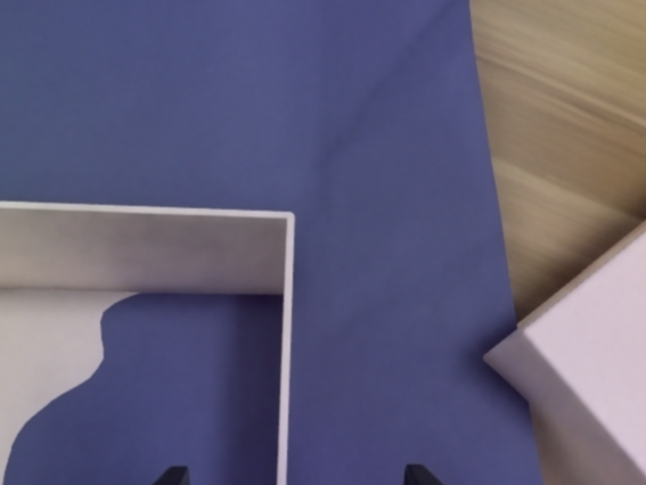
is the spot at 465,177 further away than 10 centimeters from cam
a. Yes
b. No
a. Yes
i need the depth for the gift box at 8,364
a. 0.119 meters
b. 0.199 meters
b. 0.199 meters
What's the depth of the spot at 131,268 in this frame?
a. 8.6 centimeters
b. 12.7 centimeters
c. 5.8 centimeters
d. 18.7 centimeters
d. 18.7 centimeters
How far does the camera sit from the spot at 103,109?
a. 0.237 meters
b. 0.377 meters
a. 0.237 meters
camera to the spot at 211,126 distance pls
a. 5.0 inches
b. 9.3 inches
b. 9.3 inches
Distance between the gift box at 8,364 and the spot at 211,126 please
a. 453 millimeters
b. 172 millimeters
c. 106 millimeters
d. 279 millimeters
c. 106 millimeters
